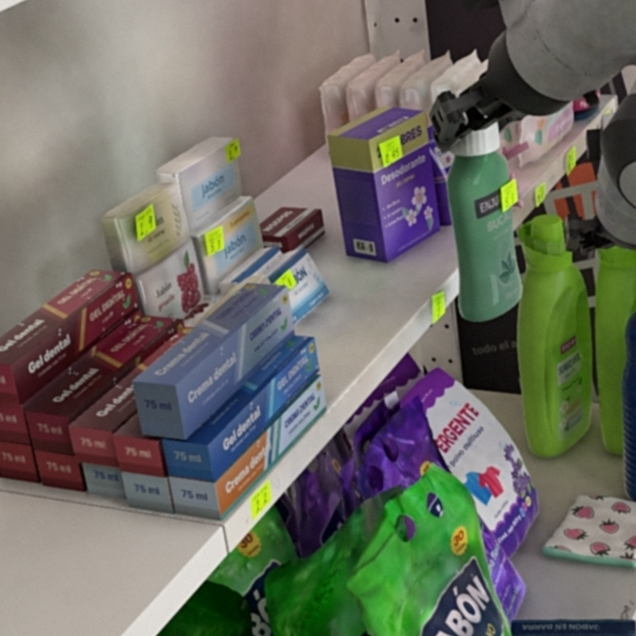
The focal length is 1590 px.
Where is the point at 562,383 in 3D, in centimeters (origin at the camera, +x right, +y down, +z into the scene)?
(29.8, 8.0, 193.2)

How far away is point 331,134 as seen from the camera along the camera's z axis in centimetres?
148.2

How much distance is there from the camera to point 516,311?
210.6 cm

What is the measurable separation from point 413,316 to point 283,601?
0.891ft

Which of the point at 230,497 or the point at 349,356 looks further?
the point at 349,356

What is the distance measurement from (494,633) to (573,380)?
0.572 m

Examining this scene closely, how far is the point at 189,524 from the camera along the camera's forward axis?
1.125m

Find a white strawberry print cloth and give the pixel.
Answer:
[603, 523]

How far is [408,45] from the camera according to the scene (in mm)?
1980

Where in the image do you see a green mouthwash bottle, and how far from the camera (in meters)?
[477, 250], 1.355 meters

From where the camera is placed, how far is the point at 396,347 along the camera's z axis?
4.471ft

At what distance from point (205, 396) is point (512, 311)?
3.417ft

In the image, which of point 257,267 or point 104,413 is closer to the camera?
point 104,413

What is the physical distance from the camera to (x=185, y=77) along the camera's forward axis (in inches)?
63.05

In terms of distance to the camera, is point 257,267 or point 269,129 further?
point 269,129

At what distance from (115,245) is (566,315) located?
0.763 metres

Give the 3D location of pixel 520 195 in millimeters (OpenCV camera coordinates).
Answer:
(207, -126, 1627)

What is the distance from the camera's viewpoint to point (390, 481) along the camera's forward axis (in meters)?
1.597

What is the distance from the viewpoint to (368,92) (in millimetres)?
1763
